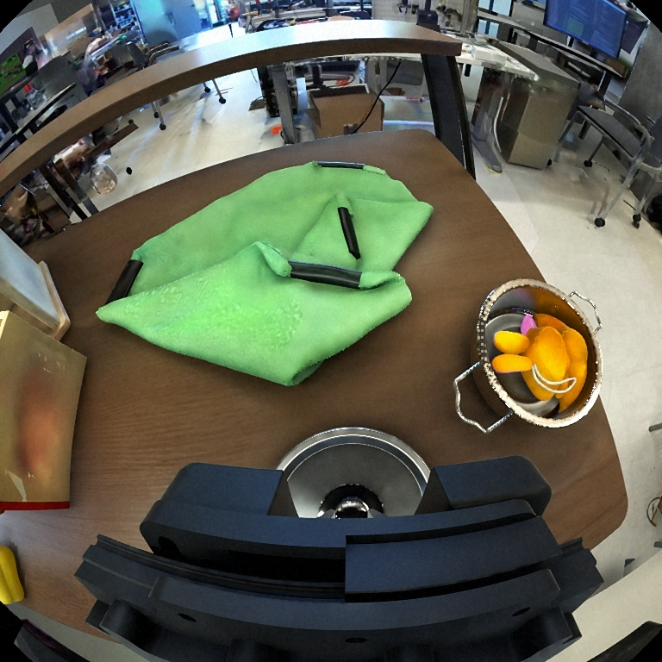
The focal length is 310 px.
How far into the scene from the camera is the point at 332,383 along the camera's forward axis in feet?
0.613

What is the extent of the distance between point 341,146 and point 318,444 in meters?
0.301

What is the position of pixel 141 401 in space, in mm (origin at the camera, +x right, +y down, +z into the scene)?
(-135, 50, 187)

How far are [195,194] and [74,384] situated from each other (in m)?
0.219

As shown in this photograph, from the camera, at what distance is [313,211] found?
0.243 metres

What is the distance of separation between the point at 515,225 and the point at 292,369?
1394 millimetres

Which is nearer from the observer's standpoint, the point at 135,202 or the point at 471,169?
the point at 471,169

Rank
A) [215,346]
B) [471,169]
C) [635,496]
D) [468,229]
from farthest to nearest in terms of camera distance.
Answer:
[635,496], [471,169], [468,229], [215,346]

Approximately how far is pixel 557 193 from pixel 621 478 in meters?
1.760

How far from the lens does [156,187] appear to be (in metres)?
0.296

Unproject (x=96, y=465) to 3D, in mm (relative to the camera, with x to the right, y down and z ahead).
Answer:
(-174, 100, 166)

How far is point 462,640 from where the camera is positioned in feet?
0.074

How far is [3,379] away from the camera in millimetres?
111

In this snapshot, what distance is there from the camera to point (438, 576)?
2.7cm

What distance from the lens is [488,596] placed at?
0.021m

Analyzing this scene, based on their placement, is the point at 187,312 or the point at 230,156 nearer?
the point at 187,312

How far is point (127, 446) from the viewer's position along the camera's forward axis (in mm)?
173
